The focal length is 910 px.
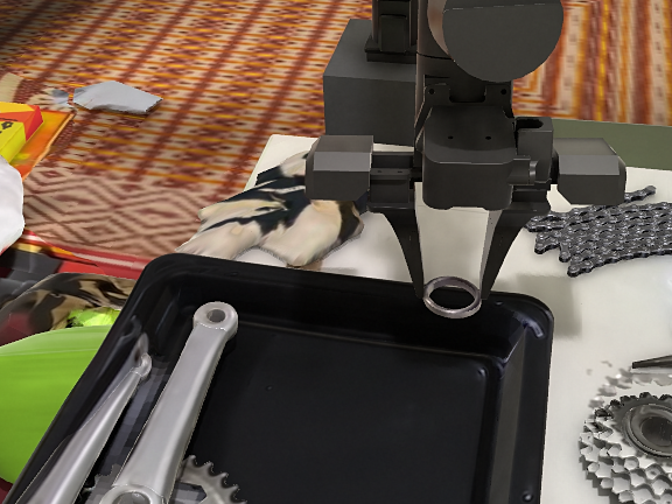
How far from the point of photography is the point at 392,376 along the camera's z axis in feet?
2.042

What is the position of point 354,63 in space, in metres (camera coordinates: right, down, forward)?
(0.020, -0.206, 0.989)

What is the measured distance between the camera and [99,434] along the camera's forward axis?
1.848 feet

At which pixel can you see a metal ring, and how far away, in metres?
(443, 310), 0.575 metres

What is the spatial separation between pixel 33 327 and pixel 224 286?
0.476 meters

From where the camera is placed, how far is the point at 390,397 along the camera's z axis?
1.995 feet

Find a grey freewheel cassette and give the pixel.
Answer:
[658,464]

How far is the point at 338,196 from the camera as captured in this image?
0.539 m

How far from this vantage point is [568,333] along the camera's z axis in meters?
0.658

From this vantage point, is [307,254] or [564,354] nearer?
[564,354]

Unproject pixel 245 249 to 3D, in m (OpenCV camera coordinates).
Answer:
(-0.074, -0.002, 0.739)

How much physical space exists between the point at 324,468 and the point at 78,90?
1.140 meters

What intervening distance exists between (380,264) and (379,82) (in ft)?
0.999

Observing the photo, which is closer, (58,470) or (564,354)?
(58,470)

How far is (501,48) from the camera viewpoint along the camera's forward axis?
434 millimetres

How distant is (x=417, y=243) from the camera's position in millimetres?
565

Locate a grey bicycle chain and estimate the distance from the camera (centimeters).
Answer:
(588, 246), 72.0 centimeters

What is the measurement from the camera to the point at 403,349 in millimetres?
642

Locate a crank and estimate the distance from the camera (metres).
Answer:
(58,489), 0.523 metres

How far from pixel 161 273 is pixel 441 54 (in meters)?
0.279

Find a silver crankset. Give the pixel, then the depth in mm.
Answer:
(201, 351), 605 mm

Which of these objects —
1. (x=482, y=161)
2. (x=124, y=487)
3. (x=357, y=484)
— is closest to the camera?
(x=482, y=161)
